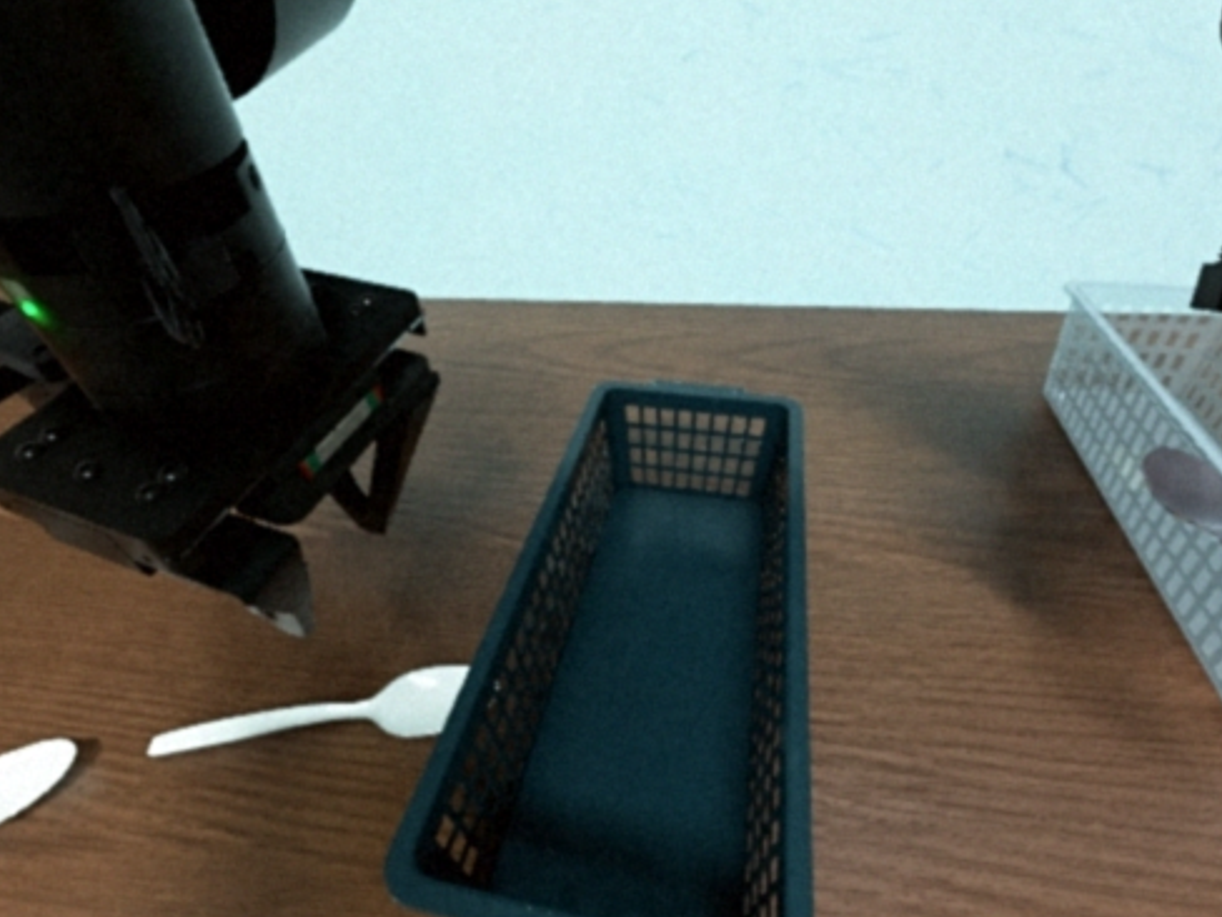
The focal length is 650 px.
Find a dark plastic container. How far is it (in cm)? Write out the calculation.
Pixel: (637, 873)
Opposite edges: (460, 689), (808, 689)
Size in the image = 808 − 460 = 348 px
Physical size ≈ 13.1 cm
Distance = focal length × physical size ÷ size in the image = 650 × 13.1 ÷ 348 = 24.5 cm
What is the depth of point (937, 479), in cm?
44.8
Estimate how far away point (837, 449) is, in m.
0.477
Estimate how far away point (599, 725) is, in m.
0.312
